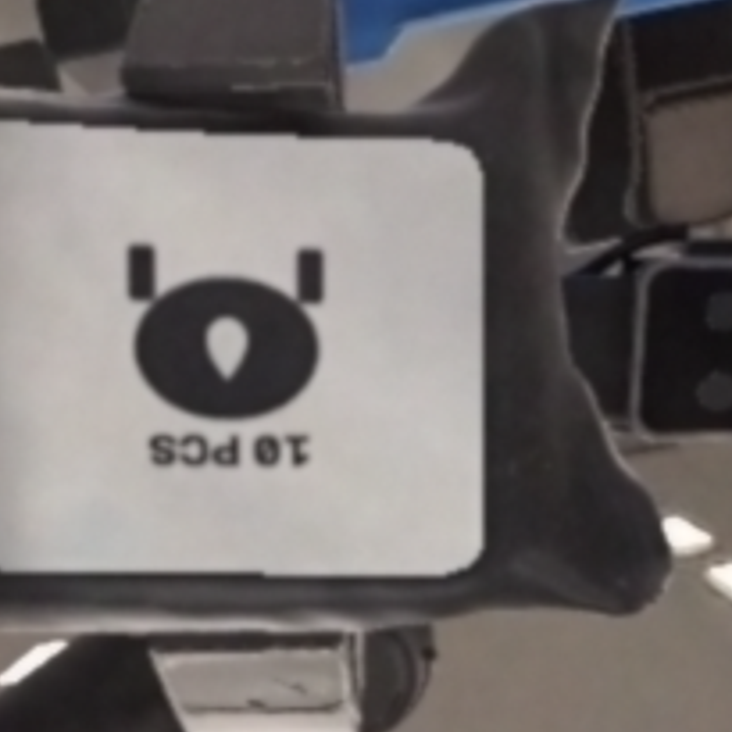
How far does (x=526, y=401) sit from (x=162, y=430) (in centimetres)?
4.6

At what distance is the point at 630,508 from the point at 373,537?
37 millimetres

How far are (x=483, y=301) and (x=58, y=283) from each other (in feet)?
0.171

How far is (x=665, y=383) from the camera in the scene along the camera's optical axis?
14.18 inches

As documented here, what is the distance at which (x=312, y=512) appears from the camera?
18.3 centimetres

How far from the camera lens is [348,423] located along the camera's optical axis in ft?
0.600

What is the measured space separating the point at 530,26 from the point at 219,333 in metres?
0.059

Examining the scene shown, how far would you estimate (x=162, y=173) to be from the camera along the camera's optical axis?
18.3 cm

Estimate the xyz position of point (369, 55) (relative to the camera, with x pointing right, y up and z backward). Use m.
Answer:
(0.002, 0.124, -0.617)

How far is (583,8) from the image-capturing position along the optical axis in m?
0.204

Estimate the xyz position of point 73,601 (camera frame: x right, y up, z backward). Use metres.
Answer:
(-0.037, -0.030, -0.186)

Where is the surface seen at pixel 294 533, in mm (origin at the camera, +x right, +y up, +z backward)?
(-9, -21, -183)

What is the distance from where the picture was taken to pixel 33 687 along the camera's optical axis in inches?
19.70

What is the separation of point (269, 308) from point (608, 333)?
20.0cm

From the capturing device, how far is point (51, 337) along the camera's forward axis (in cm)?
18.2

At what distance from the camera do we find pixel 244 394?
0.182 metres

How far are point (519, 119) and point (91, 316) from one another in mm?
60

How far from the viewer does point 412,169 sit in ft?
0.611
